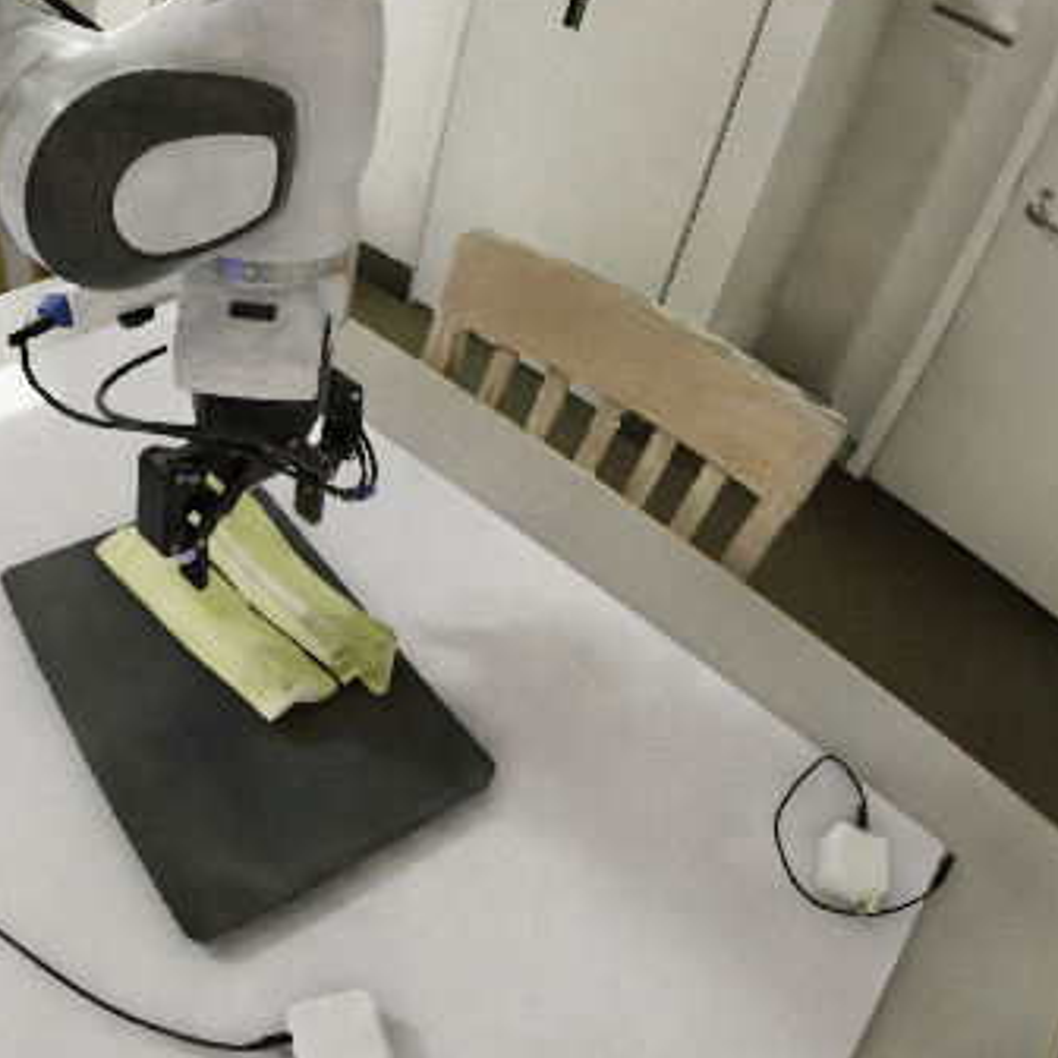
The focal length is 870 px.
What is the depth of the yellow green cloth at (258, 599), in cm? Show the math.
Physical span ~ 9.3 cm
Edge pixels: (203, 660), (299, 557)
Span in pixels = sqrt((299 - 203)**2 + (660 - 557)**2) = 141 px
Distance = focal length * physical span / span in pixels = 870 * 9.3 / 141 = 57.4 cm
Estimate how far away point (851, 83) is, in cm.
167.8
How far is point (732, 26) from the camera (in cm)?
148.7
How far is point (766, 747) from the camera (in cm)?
60.8
